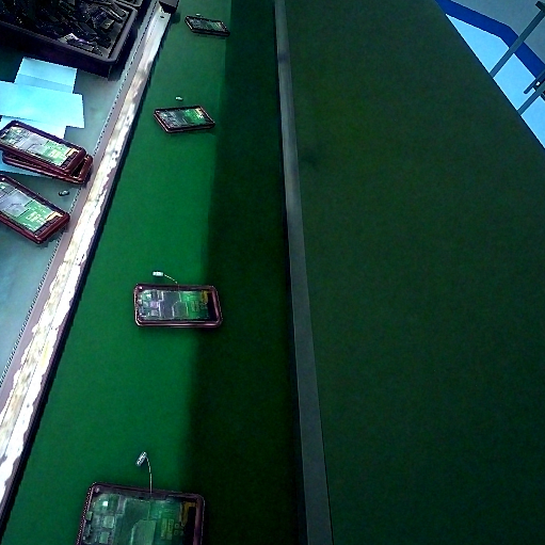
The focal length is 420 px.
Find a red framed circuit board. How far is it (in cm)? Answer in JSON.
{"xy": [109, 522], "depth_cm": 37.4}
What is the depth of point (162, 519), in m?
0.39
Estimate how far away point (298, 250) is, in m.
0.66
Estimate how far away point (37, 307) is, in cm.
47.3
